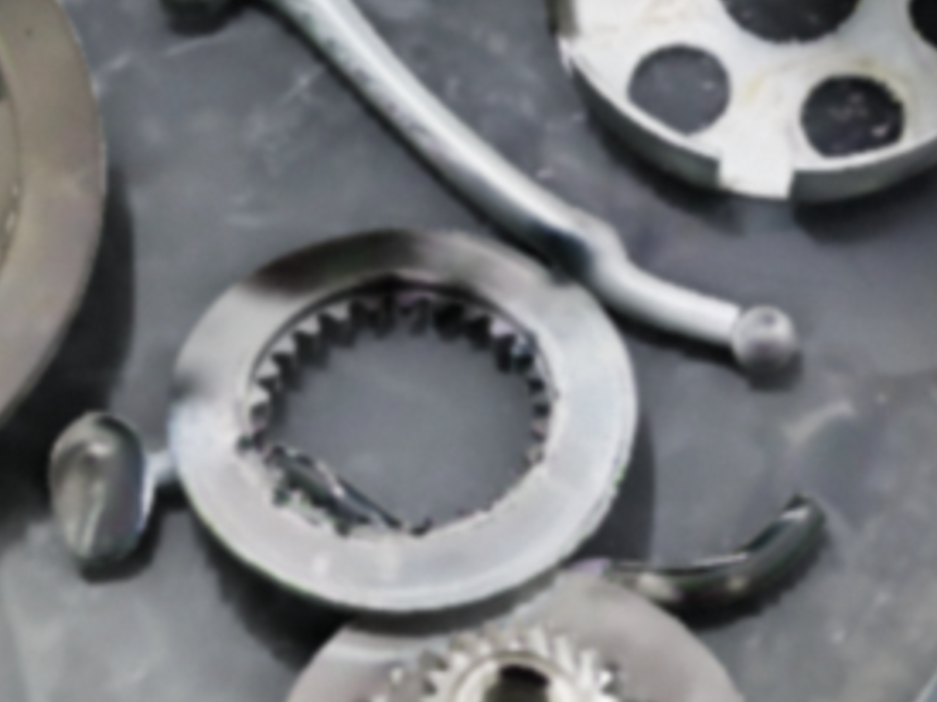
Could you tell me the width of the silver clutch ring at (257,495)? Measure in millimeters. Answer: It measures about 95 millimeters.
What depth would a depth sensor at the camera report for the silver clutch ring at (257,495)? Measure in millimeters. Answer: Depth: 849 millimeters.
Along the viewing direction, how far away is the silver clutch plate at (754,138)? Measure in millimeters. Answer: Somewhere near 892 millimeters.
